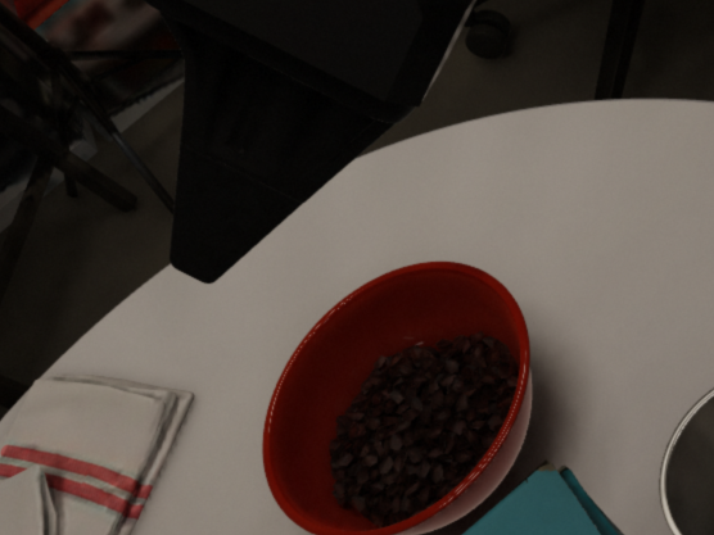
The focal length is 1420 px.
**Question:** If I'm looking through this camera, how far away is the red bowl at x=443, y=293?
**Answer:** The camera is separated from the red bowl at x=443, y=293 by 76.9 cm.

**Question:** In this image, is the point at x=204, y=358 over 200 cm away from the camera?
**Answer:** no

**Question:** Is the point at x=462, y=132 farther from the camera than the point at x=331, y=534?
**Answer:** yes

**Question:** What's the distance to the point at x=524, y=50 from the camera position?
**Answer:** The z-distance from the camera to the point at x=524, y=50 is 208.4 cm.

